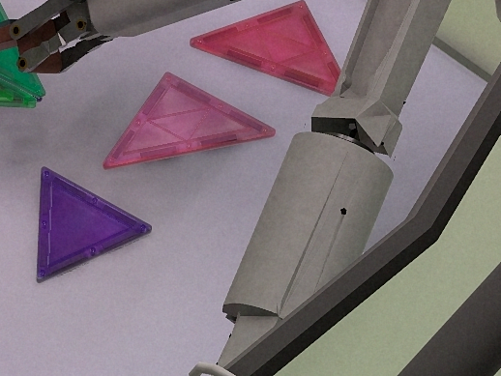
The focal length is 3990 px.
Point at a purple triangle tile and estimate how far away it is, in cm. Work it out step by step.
Location: (78, 211)
Edge pixels: (38, 224), (151, 229)
Size in the image = √((151 − 38)² + (229 − 224)²) = 113 px
True size ≈ 6.3 cm
Depth = focal length × true size / size in the image = 3990 × 6.3 / 113 = 222.5 cm
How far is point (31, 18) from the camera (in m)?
2.128
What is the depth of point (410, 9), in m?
1.964
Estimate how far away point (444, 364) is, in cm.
97.0
